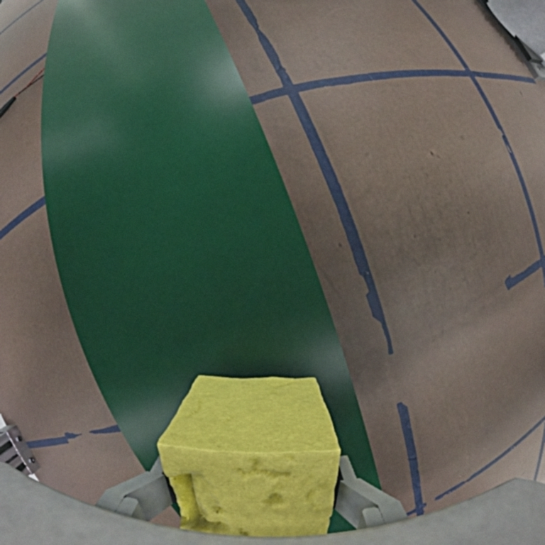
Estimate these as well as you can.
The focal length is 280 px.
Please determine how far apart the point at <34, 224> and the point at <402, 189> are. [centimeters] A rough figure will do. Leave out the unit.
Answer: 36
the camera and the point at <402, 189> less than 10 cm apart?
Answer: No
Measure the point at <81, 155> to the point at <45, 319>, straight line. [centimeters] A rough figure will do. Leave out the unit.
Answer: 17
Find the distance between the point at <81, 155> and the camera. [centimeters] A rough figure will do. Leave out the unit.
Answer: 14
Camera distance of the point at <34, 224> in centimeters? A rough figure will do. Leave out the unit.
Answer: 21
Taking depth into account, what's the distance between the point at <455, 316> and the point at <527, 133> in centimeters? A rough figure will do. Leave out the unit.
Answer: 27
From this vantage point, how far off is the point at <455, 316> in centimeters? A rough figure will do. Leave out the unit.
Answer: 22
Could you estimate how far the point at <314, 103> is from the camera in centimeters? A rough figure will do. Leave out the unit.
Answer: 22
